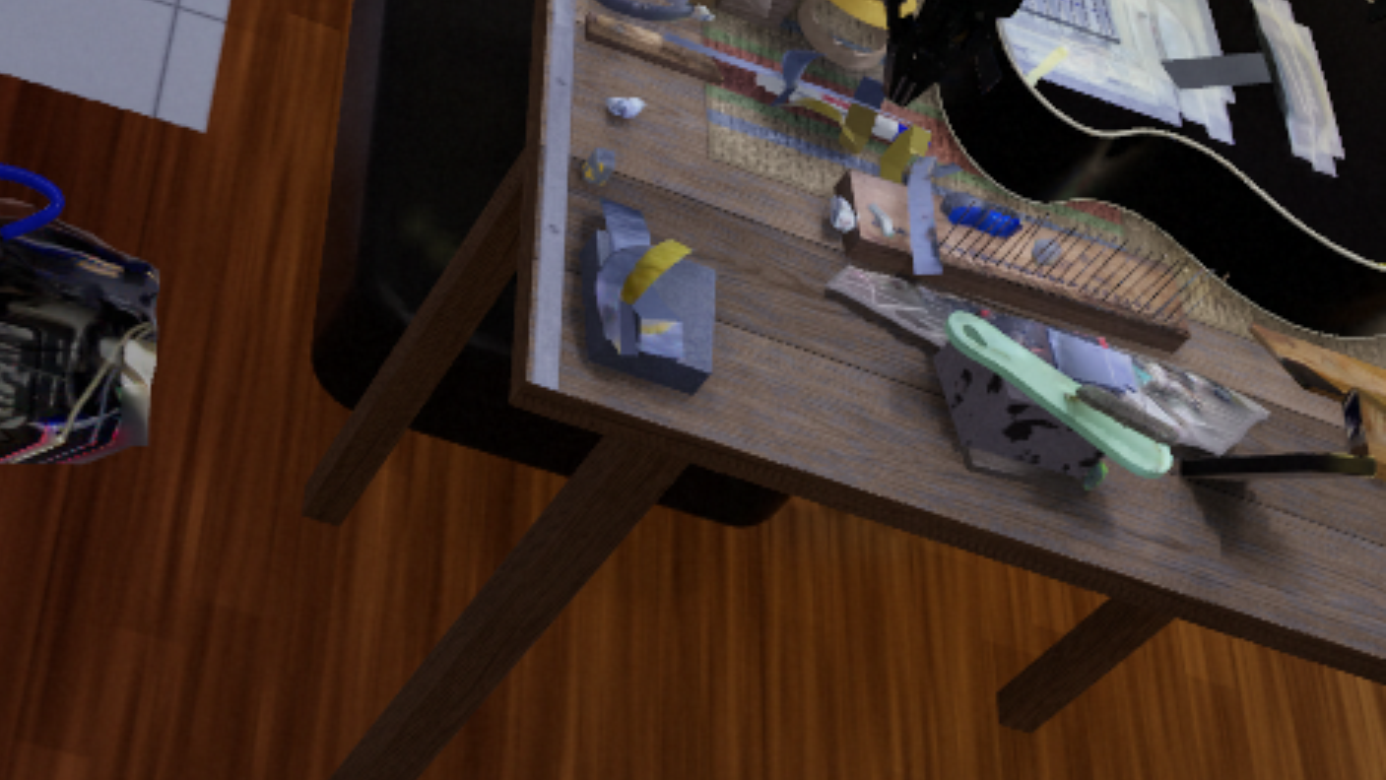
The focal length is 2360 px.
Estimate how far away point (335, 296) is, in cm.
251.3
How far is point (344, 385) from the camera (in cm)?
251.3
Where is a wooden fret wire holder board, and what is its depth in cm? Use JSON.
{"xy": [1086, 285], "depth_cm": 182.2}
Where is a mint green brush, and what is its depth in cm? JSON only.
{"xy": [1148, 459], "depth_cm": 165.8}
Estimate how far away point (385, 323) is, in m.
2.432
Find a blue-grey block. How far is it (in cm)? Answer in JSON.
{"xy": [695, 282], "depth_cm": 165.7}
